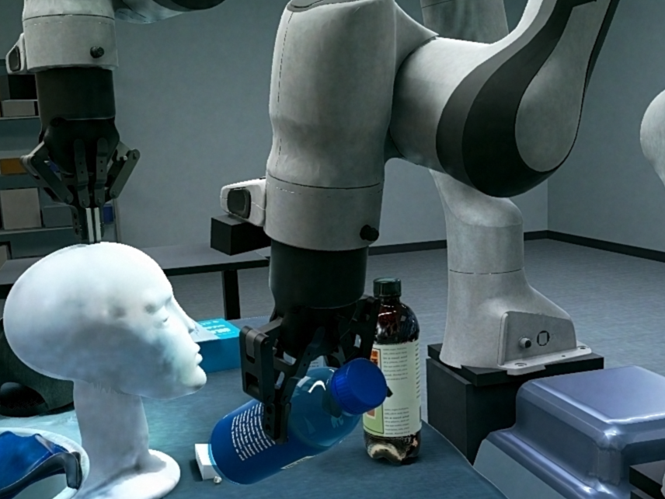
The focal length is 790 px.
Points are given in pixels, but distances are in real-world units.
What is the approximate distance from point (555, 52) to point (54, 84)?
46.7 cm

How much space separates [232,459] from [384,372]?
0.726 ft

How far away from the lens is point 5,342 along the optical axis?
3.464 ft

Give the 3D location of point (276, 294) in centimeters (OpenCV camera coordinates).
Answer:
(-4.2, 3.5, 59.8)

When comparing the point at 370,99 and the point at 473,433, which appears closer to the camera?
the point at 370,99

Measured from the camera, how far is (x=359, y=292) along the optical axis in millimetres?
602

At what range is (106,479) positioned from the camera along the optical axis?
0.799 meters

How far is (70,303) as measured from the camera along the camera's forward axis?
2.454 feet

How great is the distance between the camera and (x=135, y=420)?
0.816 meters

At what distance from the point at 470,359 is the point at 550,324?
130 mm

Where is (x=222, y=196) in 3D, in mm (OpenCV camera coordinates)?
(-88, -43, 631)

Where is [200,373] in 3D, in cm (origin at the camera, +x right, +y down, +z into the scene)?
(-14.1, 13.3, 83.9)

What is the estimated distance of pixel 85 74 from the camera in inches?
29.56

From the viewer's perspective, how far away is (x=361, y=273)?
0.598m

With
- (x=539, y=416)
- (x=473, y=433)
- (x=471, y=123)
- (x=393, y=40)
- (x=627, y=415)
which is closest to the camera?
(x=471, y=123)

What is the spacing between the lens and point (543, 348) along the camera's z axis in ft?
3.860

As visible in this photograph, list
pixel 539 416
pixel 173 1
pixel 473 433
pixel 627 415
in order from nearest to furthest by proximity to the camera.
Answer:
pixel 173 1, pixel 627 415, pixel 539 416, pixel 473 433

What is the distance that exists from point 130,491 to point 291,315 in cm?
33.0

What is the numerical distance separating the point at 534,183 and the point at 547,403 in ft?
1.848

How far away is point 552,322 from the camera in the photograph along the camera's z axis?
3.867 feet

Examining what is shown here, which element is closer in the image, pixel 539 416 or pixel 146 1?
pixel 146 1

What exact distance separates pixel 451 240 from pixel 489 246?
59 millimetres
